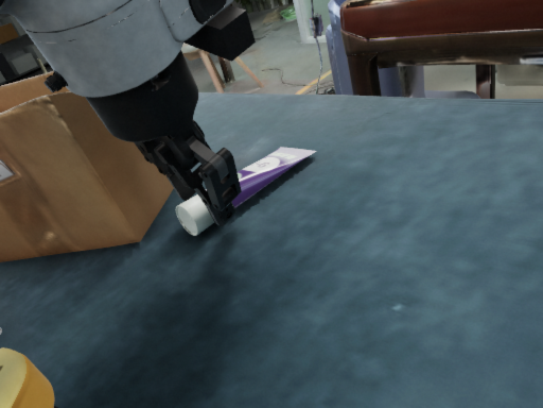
The toothpaste tube at (x=249, y=187) and the point at (x=246, y=277) are 0.113 m apart.
The camera is separated from the toothpaste tube at (x=249, y=187) by 0.441 m.
In this image, the depth of the point at (x=459, y=324) is roughly 0.270 m.
The distance between the camera and the point at (x=454, y=352) comes out to 0.256 m.
Measured point to point, the point at (x=454, y=352) and the point at (x=338, y=361) are 0.068 m apart.
Measured from the camera, the point at (x=504, y=119) sits behind the point at (x=246, y=277) by 0.090 m.
The actual distance between the point at (x=458, y=222) and the point at (x=459, y=324) is close to 0.100 m.
The image puts the point at (x=458, y=222) at a depth of 0.343 m.
